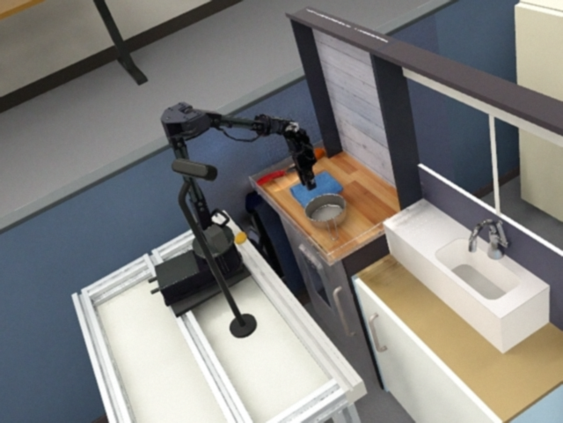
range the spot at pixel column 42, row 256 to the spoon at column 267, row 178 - 2.0 feet
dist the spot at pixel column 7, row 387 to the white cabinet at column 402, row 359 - 3.4 feet
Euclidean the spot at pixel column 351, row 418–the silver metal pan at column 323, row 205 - 1.7 feet
